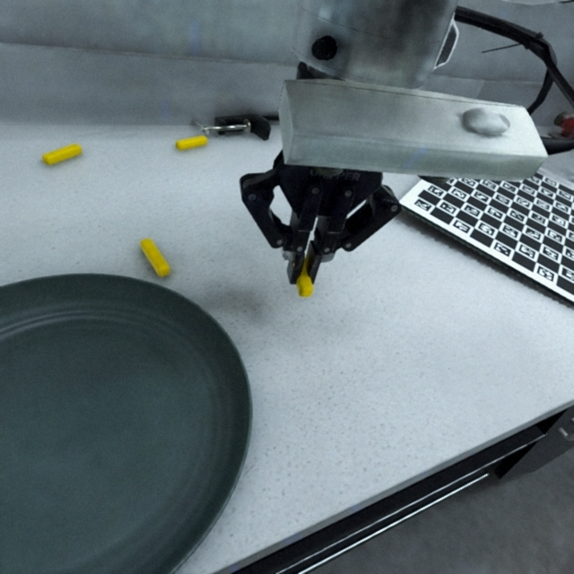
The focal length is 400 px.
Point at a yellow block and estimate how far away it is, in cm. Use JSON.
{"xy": [56, 156], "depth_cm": 51.4}
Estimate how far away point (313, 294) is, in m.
0.430
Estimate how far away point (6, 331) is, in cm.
31.8
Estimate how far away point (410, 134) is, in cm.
18.6
